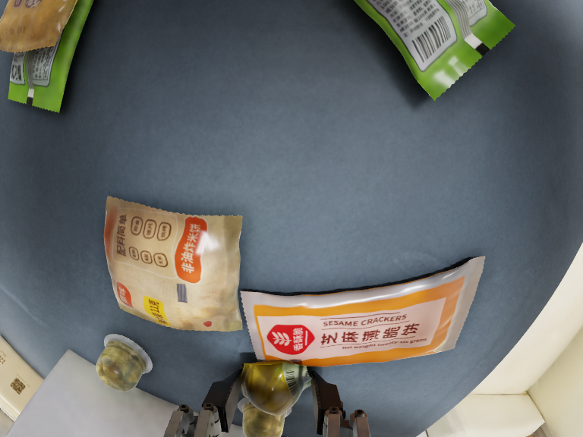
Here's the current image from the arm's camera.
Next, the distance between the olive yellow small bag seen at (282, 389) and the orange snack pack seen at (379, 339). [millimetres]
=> about 68mm
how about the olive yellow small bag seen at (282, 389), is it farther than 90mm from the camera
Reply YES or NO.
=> YES
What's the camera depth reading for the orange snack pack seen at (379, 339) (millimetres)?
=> about 153mm
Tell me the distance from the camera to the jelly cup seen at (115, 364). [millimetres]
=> about 154mm
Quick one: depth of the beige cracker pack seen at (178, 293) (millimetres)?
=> about 139mm
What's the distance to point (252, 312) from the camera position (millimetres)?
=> about 149mm
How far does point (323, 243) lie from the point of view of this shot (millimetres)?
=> about 148mm
